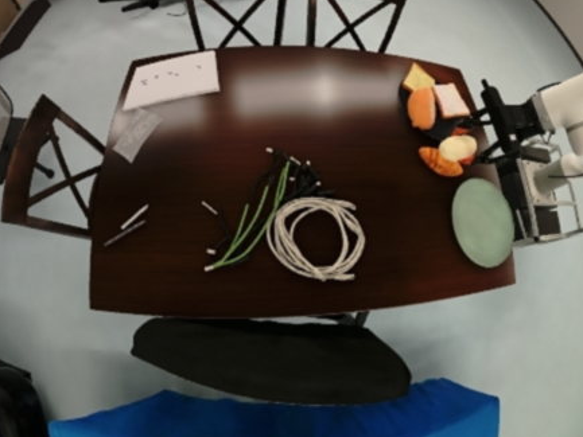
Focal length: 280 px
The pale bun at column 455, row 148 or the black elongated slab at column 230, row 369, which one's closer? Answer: The black elongated slab
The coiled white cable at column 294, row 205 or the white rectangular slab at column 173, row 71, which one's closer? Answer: The coiled white cable
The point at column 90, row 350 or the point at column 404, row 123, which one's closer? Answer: The point at column 404, row 123
